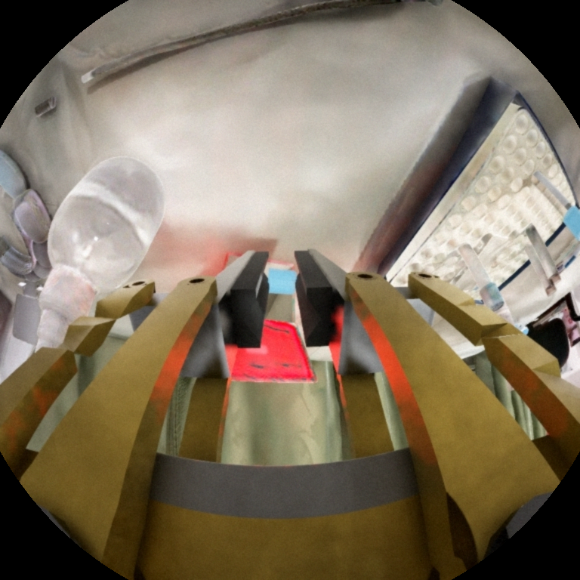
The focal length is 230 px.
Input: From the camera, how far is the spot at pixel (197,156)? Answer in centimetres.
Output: Approximately 10.3 centimetres.
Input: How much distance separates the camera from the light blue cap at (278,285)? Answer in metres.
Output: Approximately 0.128 metres.
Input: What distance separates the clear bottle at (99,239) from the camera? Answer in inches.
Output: Approximately 2.9 inches.
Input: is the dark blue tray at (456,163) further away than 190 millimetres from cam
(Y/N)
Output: N.
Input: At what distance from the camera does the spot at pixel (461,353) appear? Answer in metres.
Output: Approximately 0.526 metres.
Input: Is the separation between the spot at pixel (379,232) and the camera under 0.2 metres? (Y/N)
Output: Y.
